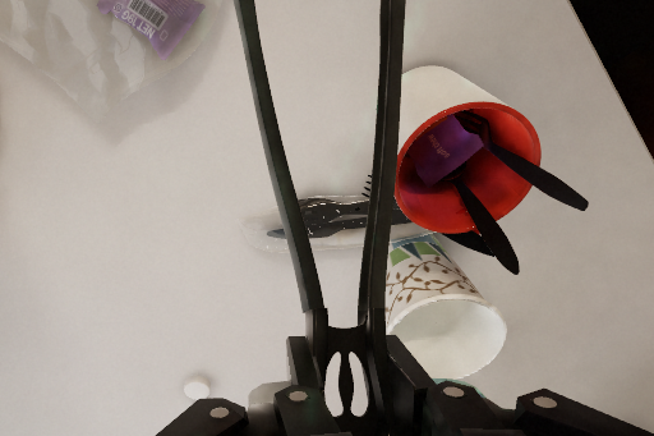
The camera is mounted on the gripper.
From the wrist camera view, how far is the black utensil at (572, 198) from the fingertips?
199mm.
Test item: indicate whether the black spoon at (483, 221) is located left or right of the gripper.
Right.
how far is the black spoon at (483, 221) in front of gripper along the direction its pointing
166mm.
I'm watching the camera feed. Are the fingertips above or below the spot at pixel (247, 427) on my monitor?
Above.
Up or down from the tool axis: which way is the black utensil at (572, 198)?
Up.
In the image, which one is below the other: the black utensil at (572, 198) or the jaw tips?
The jaw tips.
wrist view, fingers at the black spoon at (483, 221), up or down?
Up.
